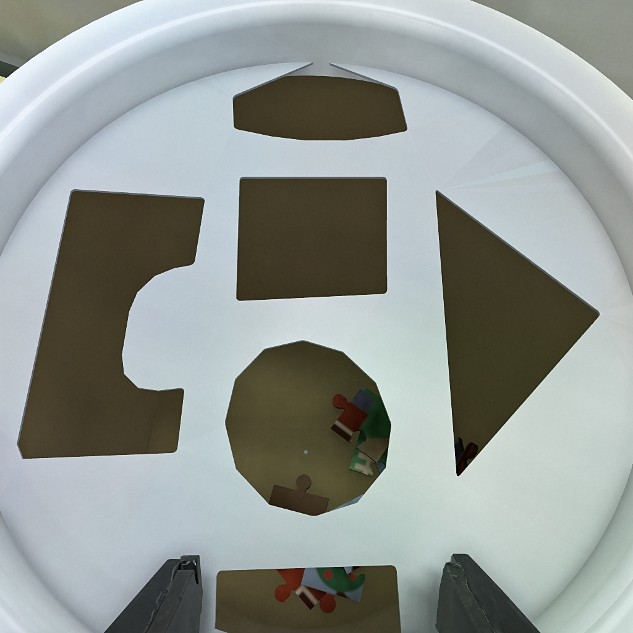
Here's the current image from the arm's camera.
Input: What is the remaining forward travel for the fingers to reach the surface at (61, 297)? Report lengths in millimetres.
Output: roughly 105 mm
Input: How far is the surface at (559, 181) from the end of the gripper fingers? Report lengths in millimetres.
Output: roughly 108 mm
Input: Relative to the gripper's current aim, how far over and up or down is the surface at (61, 297)? Report lengths in millimetres.
Output: left 84 mm and up 8 mm
Input: Does the end effector need a leftward or rightward shift to align with the surface at (91, 497)?
Output: left
